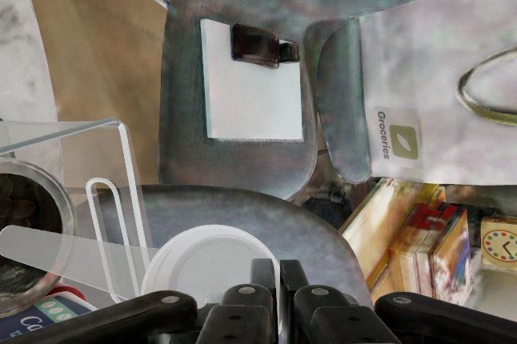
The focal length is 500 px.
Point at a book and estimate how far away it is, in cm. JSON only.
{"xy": [458, 280], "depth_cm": 160.5}
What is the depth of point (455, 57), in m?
1.10
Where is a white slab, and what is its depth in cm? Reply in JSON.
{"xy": [254, 110], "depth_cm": 95.8}
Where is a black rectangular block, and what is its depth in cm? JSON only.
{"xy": [252, 42], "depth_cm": 92.3}
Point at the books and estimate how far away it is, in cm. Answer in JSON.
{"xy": [410, 225], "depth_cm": 160.1}
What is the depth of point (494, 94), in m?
1.08
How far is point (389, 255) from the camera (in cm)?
154.9
